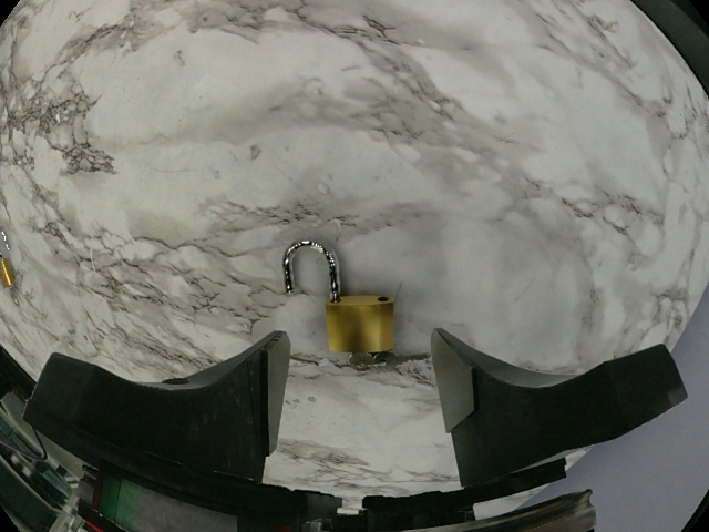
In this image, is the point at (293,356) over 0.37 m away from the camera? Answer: Nope
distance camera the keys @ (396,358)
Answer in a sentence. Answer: The camera is 0.177 m from the keys @ (396,358).
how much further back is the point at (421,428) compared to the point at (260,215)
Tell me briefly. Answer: Roughly 0.057 m farther from the camera.
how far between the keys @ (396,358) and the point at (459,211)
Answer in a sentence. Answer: They're about 0.097 m apart.
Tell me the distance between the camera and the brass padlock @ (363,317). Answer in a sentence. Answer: The depth is 0.156 m.
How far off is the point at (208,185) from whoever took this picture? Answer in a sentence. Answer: I'd estimate 0.145 m.
